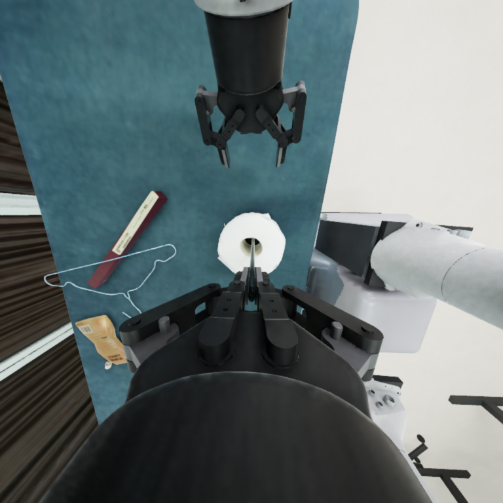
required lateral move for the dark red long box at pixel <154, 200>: left
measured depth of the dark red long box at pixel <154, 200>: 34.4 centimeters
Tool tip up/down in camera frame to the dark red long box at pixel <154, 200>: up
